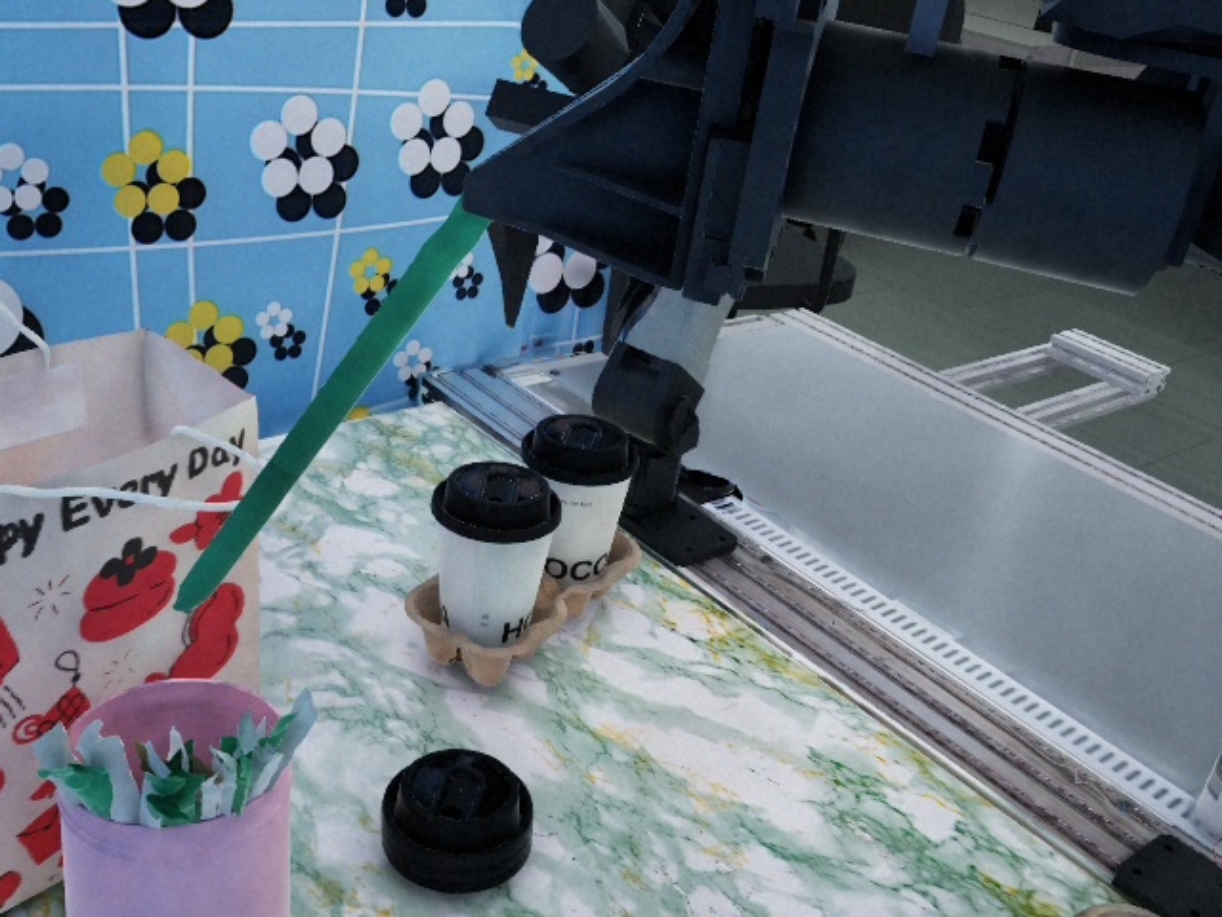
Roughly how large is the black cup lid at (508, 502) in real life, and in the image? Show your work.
Actual size ≈ 9.0 cm
Edges: (431, 502), (560, 502)
Size in pixels = 560 - 431 = 129 px
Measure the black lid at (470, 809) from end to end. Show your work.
Actual size ≈ 9.0 cm
Edges: (380, 809), (532, 809)
Size in pixels = 532 - 380 = 152 px
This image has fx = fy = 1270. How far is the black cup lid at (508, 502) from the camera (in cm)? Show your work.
Distance = focal length × actual size / size in pixels = 1270 × 9.0 / 129 = 88.6 cm
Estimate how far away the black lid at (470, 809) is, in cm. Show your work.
Distance = focal length × actual size / size in pixels = 1270 × 9.0 / 152 = 75.2 cm
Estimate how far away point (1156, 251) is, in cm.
33.8
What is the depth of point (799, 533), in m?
1.161
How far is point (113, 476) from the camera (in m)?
0.604
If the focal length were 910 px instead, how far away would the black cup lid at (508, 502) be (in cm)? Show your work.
Distance = focal length × actual size / size in pixels = 910 × 9.0 / 129 = 63.5 cm
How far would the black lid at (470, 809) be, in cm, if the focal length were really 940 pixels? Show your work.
Distance = focal length × actual size / size in pixels = 940 × 9.0 / 152 = 55.7 cm
